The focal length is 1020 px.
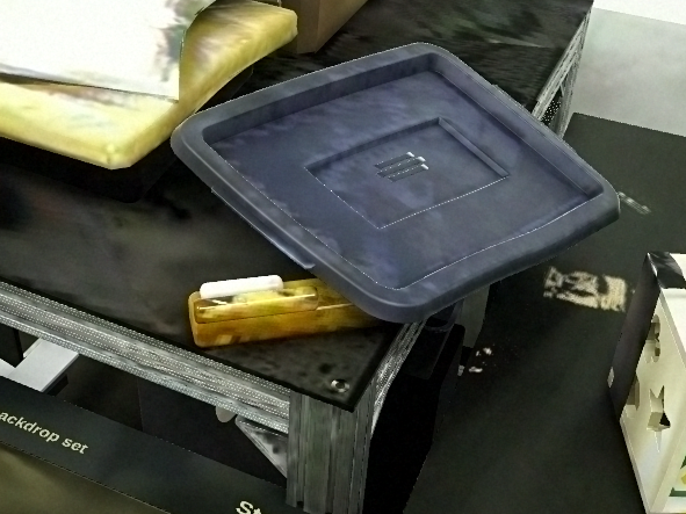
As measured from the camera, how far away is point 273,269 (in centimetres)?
84.9

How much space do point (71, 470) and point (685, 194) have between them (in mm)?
685

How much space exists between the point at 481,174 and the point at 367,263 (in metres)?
0.21

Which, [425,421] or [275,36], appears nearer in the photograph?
[275,36]

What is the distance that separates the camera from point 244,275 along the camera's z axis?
841 mm

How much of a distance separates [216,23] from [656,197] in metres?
0.49

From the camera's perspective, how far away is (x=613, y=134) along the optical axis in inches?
46.65

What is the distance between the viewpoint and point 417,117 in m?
0.97

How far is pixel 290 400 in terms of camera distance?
760mm

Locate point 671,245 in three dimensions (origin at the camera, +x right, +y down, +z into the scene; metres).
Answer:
(0.325, -0.011, 1.027)

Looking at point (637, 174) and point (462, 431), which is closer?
point (462, 431)

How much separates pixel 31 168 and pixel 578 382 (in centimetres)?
52.4

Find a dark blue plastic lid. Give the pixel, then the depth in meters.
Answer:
(441, 190), 0.909 meters

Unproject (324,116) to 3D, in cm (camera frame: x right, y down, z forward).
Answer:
(-1.7, -12.7, 92.6)

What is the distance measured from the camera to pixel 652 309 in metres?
0.77

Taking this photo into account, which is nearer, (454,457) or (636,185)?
(454,457)

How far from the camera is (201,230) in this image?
88.4 cm

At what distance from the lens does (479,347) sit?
35.44 inches
